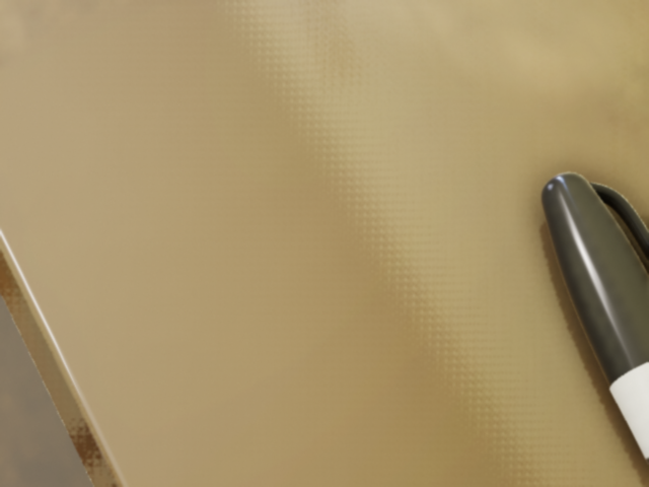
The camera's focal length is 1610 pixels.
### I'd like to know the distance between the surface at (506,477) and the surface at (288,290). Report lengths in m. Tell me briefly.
roughly 0.069 m

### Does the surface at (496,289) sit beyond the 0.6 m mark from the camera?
no

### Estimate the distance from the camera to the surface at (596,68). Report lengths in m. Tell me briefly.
0.402 m from the camera.

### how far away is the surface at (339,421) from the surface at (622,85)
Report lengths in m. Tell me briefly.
Around 0.110 m, point to point.

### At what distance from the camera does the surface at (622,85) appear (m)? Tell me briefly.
Close to 0.399 m.

